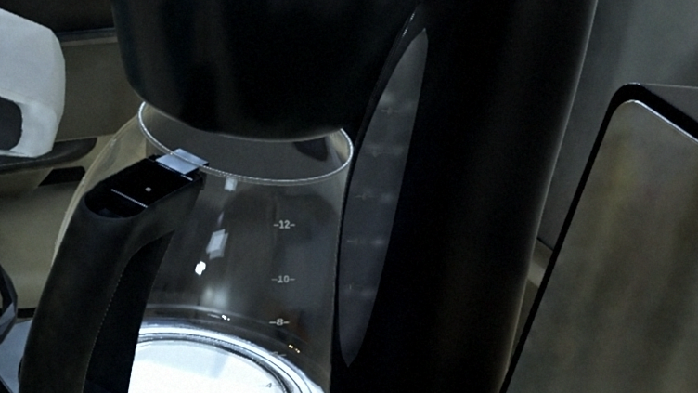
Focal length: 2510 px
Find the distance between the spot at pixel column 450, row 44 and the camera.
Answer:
1022mm
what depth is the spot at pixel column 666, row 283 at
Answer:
952mm
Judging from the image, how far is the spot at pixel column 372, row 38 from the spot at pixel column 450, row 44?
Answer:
32mm
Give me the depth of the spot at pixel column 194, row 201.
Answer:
1061mm
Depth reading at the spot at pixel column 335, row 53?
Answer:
1024mm
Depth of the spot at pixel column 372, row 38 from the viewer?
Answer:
1018mm
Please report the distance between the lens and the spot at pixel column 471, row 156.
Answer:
1058mm
